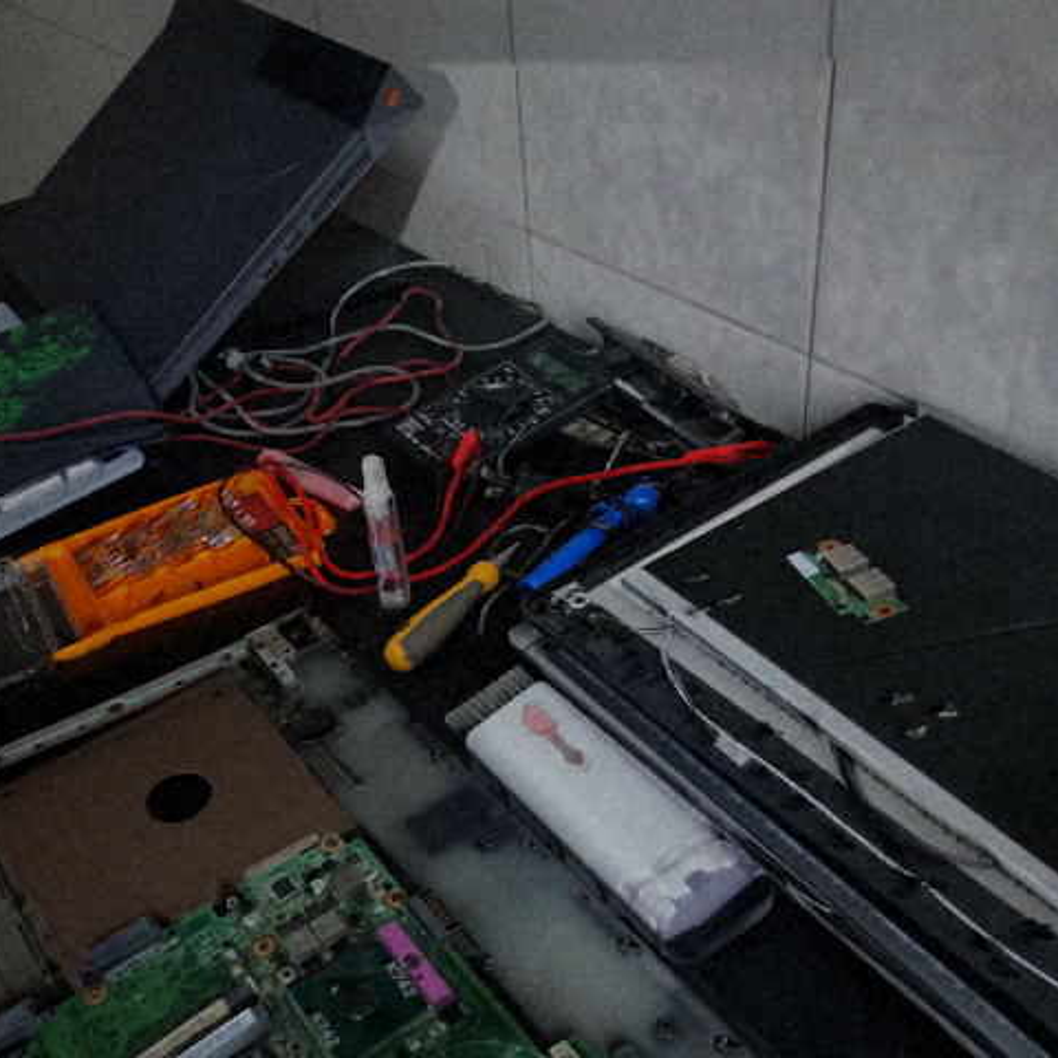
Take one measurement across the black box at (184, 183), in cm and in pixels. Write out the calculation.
Actual size ~ 24.3 cm
Edges: (81, 301), (318, 33)
Size in pixels = sqrt((318 - 81)**2 + (301 - 33)**2) = 358 px
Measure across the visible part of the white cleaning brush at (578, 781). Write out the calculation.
Actual size ~ 4.8 cm
Edges: (531, 829), (616, 743)
Size in pixels = sqrt((616 - 531)**2 + (829 - 743)**2) = 121 px
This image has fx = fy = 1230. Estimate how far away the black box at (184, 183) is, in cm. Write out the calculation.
Distance from the camera = focal length * actual size / size in pixels = 1230 * 24.3 / 358 = 83.5 cm
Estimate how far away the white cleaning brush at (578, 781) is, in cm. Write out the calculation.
Distance from the camera = focal length * actual size / size in pixels = 1230 * 4.8 / 121 = 48.8 cm
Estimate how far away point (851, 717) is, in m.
0.453
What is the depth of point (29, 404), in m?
0.739
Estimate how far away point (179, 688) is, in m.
0.553
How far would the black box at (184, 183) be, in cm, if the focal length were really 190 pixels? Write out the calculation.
Distance from the camera = focal length * actual size / size in pixels = 190 * 24.3 / 358 = 12.9 cm
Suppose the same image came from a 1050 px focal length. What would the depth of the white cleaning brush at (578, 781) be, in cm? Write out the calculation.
Distance from the camera = focal length * actual size / size in pixels = 1050 * 4.8 / 121 = 41.7 cm
